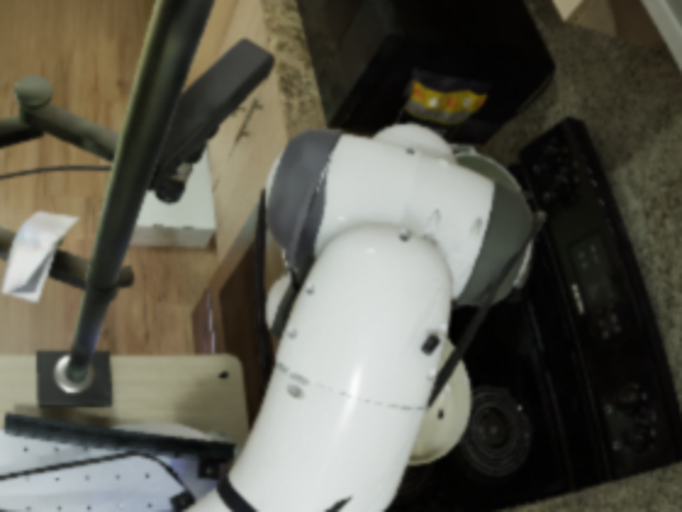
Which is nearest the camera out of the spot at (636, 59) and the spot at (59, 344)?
spot at (636, 59)
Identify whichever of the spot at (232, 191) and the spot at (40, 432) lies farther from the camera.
spot at (232, 191)
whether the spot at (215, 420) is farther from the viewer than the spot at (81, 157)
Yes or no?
No
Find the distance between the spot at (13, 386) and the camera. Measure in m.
0.80
